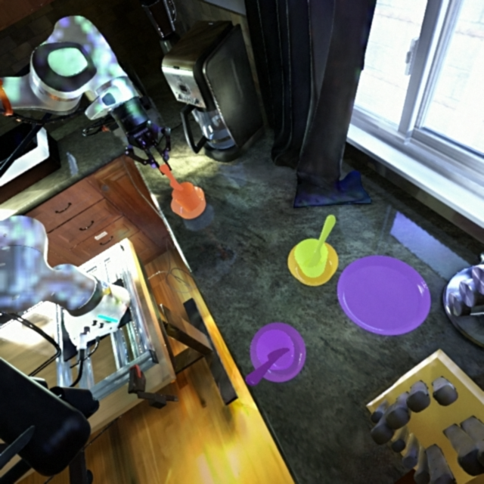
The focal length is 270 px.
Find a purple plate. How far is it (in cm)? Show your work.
Pixel: (370, 281)
Edges: (383, 256), (383, 335)
Apparent size = 335 − 256 = 79 px
Real size ≈ 18.3 cm
Distance = focal length × real size / apparent size = 270 × 18.3 / 79 = 62.5 cm
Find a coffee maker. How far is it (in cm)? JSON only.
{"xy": [223, 71], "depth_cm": 79.0}
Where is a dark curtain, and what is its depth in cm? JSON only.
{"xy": [305, 46], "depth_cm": 67.0}
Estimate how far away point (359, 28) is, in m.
0.474
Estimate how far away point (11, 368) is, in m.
0.201
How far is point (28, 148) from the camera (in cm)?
124.0
